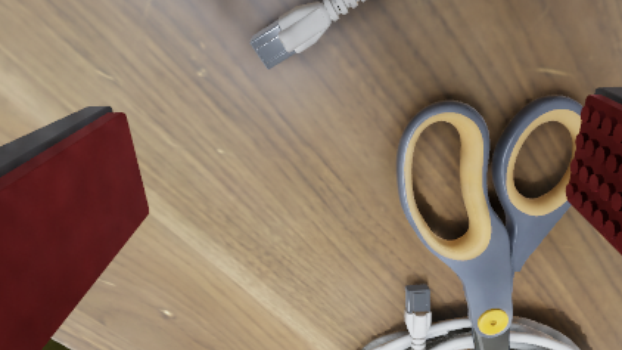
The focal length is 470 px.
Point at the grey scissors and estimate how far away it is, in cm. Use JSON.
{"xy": [495, 268], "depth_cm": 21.4}
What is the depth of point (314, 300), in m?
0.257
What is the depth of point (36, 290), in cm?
6.2
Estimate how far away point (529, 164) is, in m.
0.214
